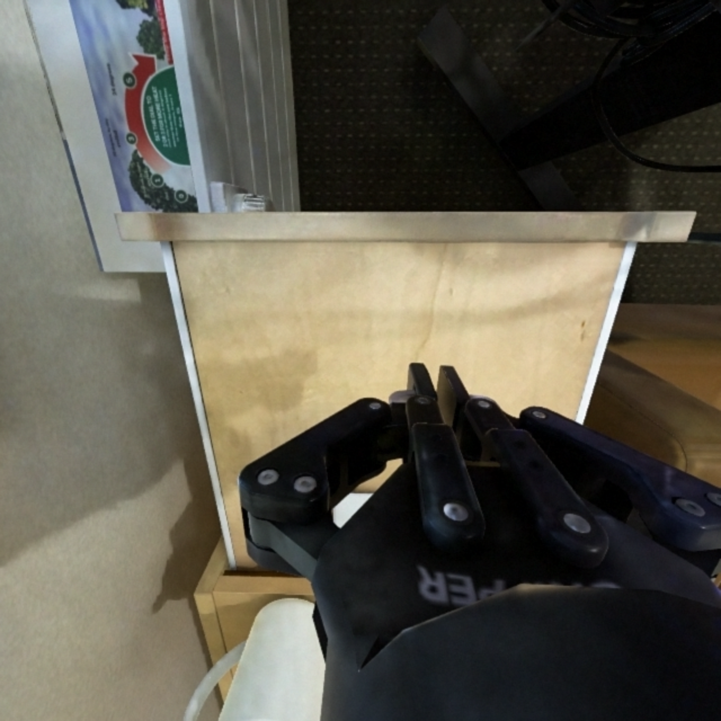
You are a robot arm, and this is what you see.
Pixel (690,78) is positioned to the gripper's right.
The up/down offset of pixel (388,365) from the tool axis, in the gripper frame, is 3.5 cm down.
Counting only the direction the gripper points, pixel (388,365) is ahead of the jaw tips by 10.5 cm.
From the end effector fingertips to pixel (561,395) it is 18.2 cm.
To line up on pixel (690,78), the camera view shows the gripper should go up.
